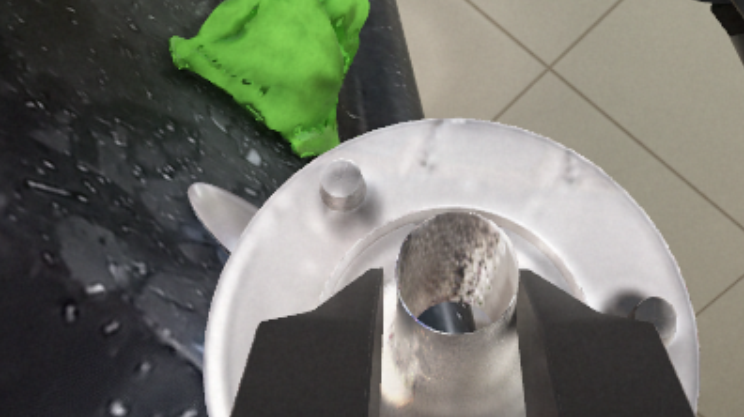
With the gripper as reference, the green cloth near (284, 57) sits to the left.
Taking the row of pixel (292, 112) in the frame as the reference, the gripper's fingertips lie below it.
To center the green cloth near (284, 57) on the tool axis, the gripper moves 7 cm left and 5 cm down.
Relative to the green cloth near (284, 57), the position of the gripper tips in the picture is lower.
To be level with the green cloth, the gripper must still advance 41 cm.
